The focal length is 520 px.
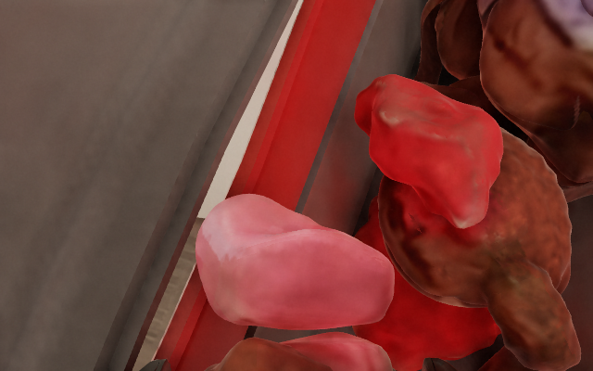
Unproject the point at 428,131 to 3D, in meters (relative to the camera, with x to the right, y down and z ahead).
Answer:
(0.027, -0.011, 0.105)

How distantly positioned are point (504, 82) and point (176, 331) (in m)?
0.104

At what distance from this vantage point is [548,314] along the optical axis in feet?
0.373

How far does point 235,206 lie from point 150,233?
0.022 metres

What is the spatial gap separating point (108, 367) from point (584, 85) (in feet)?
0.419

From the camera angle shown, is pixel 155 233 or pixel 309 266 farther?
pixel 155 233

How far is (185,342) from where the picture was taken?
10.2 cm

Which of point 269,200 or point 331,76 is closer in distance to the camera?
point 269,200

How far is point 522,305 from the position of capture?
0.115m

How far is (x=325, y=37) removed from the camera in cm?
12.9

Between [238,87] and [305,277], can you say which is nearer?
[305,277]

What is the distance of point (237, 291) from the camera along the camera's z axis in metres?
0.080

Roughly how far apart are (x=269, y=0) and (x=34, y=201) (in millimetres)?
66

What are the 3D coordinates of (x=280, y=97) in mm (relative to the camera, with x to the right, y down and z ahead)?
(-4, -20, 115)

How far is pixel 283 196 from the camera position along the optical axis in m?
0.130

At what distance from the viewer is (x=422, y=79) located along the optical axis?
204mm

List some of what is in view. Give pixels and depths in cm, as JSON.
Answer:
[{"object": "toy", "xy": [283, 282], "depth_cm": 7.7}]

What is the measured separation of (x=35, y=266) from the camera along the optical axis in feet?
0.335
